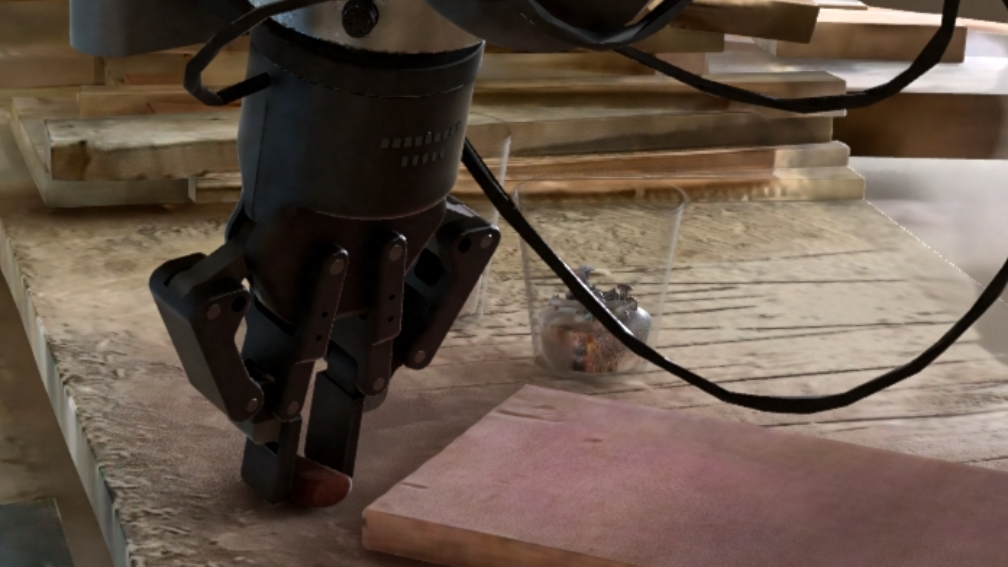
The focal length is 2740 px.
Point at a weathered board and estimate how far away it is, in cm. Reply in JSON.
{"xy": [717, 134], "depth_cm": 134.3}
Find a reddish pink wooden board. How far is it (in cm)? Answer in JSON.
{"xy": [526, 479], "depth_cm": 95.8}
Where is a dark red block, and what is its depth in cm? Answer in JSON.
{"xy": [315, 493], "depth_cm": 96.1}
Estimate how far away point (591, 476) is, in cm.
96.2
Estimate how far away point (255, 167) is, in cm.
89.5
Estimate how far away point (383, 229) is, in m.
0.930
